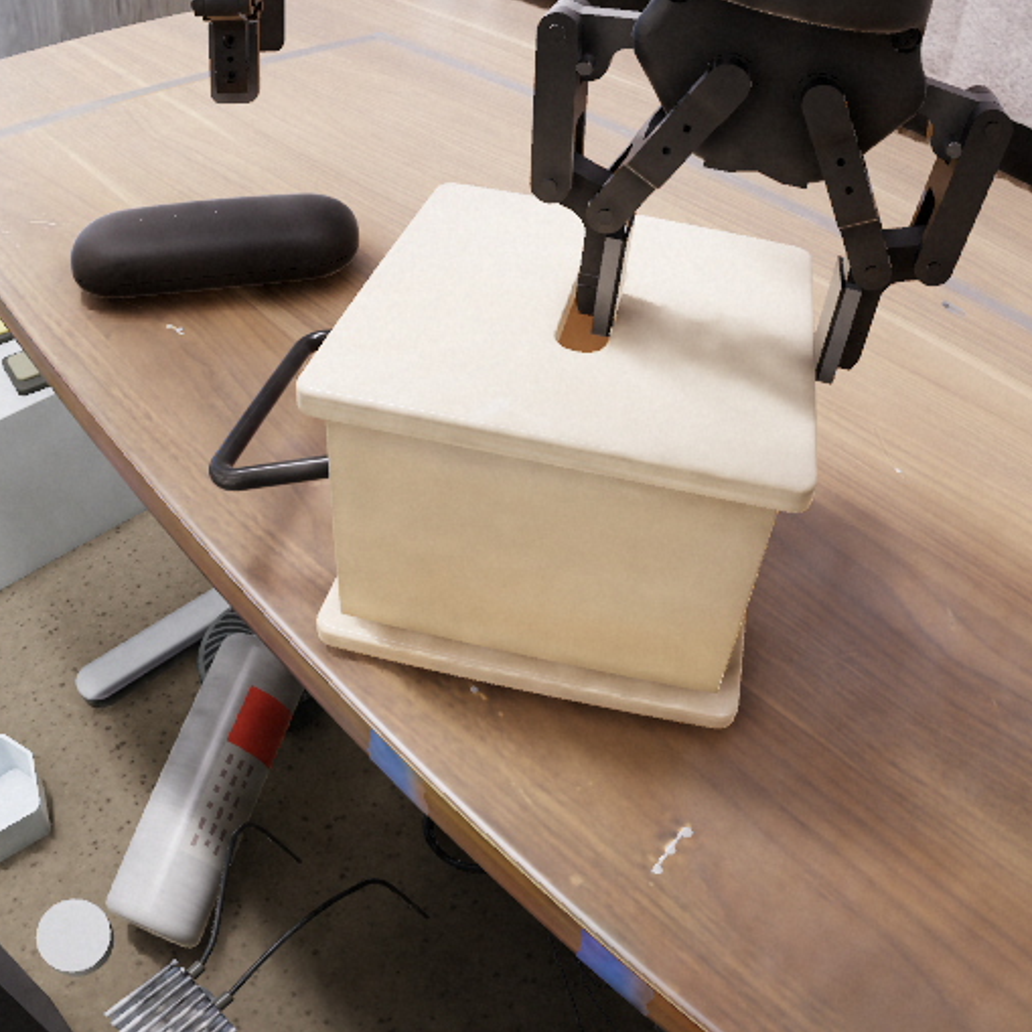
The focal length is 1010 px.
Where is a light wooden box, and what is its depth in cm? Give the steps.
Pixel: (457, 513)
Edge pixels: (298, 396), (812, 499)
Apparent size = √((812 - 298)² + (499 - 396)²) = 524 px
True size ≈ 14.6 cm
Depth = focal length · true size / apparent size = 1010 · 14.6 / 524 = 28.1 cm
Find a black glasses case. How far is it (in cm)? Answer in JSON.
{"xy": [140, 234], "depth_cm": 48.4}
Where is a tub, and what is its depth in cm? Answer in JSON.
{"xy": [1, 785], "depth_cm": 113.2}
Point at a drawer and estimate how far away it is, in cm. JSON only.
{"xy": [282, 471], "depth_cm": 33.4}
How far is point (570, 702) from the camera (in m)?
0.342
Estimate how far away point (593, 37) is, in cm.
26.8
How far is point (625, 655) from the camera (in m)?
0.333
